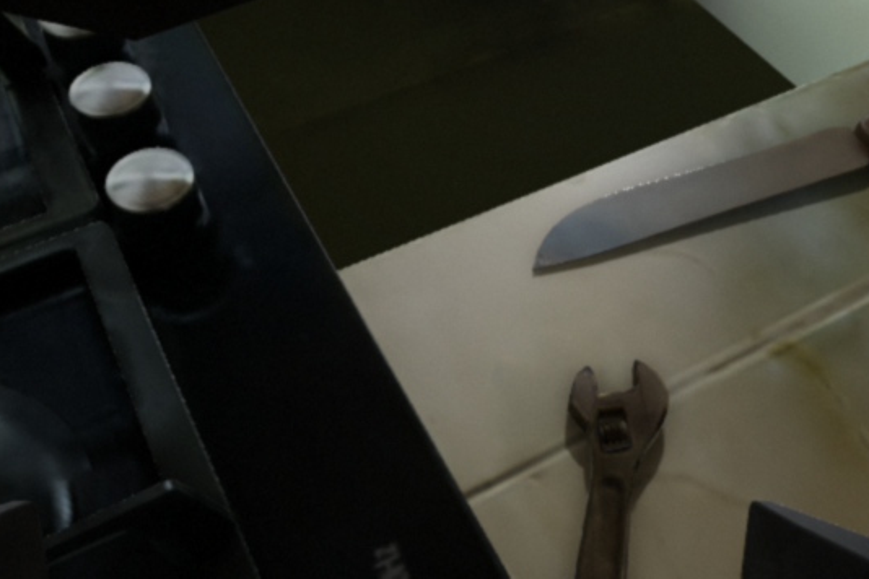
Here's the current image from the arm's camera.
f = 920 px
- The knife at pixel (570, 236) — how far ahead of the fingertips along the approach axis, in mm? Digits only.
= 364
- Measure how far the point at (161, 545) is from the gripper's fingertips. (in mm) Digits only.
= 213
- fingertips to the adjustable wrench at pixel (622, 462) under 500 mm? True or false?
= true
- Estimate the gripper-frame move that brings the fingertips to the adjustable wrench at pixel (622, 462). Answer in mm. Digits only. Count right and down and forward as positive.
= 84, 127, 248
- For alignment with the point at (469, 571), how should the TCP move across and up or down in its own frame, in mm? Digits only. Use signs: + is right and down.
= 15, 130
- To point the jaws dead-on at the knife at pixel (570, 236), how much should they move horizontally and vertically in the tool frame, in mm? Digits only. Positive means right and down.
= 72, 56
